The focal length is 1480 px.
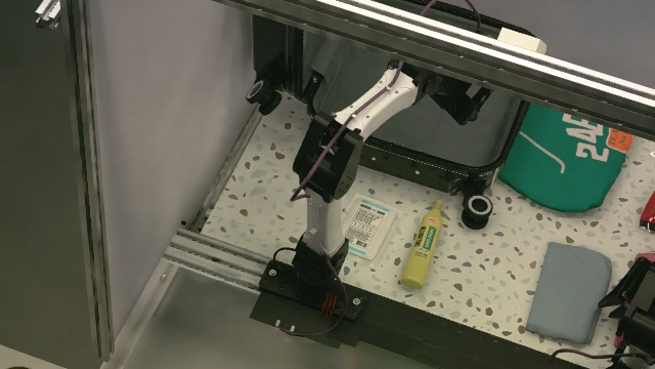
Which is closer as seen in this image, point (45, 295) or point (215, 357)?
point (215, 357)

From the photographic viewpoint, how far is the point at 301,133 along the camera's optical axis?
121.01 inches

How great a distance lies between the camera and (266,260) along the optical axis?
112.99 inches

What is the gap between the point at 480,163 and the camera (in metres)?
3.04

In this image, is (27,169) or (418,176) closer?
(418,176)

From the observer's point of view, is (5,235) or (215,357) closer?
(215,357)

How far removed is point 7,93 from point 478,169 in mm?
1697

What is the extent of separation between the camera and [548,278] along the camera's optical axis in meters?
2.88

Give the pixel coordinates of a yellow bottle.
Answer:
(417, 272)

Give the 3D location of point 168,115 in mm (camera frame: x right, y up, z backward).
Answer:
(-277, 120, -2585)

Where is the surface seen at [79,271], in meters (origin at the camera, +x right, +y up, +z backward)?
(-0.628, -0.219, -3.760)

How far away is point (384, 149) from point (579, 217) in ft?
1.40

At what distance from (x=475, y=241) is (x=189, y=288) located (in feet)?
1.88

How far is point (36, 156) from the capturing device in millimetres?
3975

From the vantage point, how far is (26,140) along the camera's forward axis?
4004 millimetres

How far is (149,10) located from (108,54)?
0.466ft

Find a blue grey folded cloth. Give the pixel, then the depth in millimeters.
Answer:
[572,320], 2819 millimeters

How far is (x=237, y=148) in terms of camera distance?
3.11 meters

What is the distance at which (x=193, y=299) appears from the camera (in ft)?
9.18
